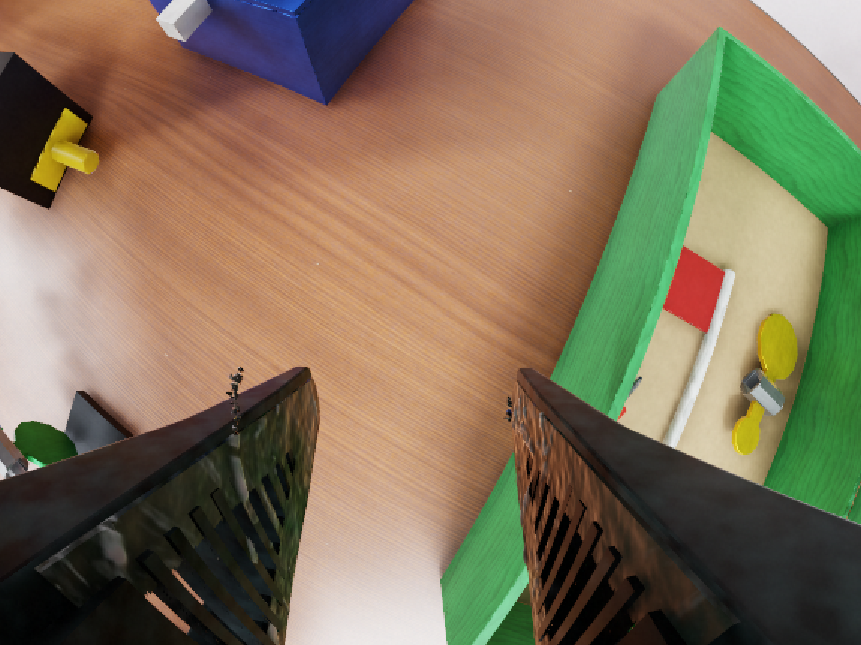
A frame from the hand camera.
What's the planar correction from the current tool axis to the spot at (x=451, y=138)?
right: 0.5 in / up: 1.3 in
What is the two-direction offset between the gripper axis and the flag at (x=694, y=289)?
right: 6.2 in / down: 1.6 in
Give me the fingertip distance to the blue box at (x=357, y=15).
8.5 in
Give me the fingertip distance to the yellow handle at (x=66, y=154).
11.6 in
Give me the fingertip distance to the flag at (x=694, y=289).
8.3 in
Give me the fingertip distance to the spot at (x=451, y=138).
7.5 in
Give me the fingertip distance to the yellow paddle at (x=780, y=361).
10.6 in
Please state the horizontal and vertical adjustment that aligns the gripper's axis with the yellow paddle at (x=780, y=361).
right: 9.1 in / down: 3.2 in
